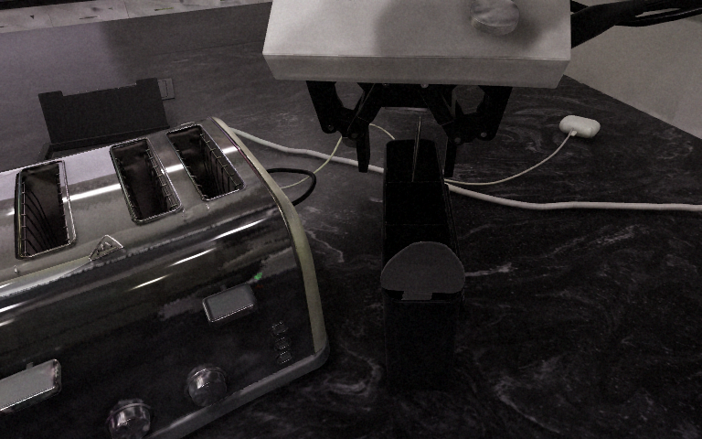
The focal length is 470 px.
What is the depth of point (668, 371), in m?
0.418
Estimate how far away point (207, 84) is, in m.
1.041
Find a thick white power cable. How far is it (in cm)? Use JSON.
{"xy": [643, 205], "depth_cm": 59.5}
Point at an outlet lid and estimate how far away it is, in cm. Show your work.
Position in the image: (95, 122)
Edge pixels: (100, 91), (106, 134)
Size in the image = √((106 - 100)² + (134 - 91)²) = 43 px
True size ≈ 7.5 cm
Distance from the camera = focal length · true size / size in the image = 470 · 7.5 / 43 = 82.0 cm
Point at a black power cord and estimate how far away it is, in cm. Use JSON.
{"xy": [312, 186], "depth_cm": 63.6}
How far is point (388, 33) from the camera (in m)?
0.208
